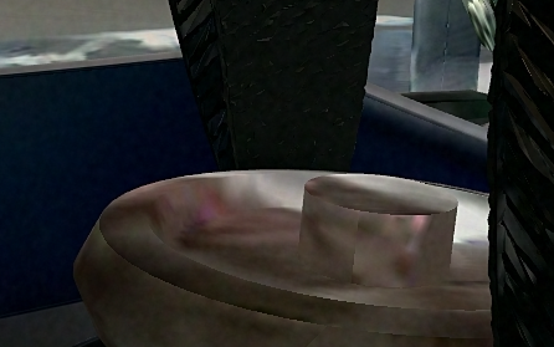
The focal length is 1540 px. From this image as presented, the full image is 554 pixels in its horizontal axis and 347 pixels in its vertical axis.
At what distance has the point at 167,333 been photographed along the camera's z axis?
16.6 centimetres

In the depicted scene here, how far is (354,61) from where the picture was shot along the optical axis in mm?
228

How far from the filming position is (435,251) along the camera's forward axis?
18.6cm

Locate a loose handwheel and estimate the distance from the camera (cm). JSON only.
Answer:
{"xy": [170, 279], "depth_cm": 16.9}

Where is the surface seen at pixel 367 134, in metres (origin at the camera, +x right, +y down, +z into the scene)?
(0.023, -0.010, 0.396)

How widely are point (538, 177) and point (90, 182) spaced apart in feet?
0.920

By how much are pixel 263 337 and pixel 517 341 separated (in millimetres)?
27

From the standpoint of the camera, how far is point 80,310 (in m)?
0.411

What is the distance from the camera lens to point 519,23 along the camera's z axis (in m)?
0.143

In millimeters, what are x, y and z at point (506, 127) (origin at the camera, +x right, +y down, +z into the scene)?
(22, -4, 145)

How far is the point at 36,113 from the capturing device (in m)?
0.400

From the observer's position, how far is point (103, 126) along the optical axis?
0.411 meters

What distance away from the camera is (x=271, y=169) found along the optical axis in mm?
223

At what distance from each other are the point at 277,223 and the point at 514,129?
68 millimetres

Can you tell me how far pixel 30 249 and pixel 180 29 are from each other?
0.181m
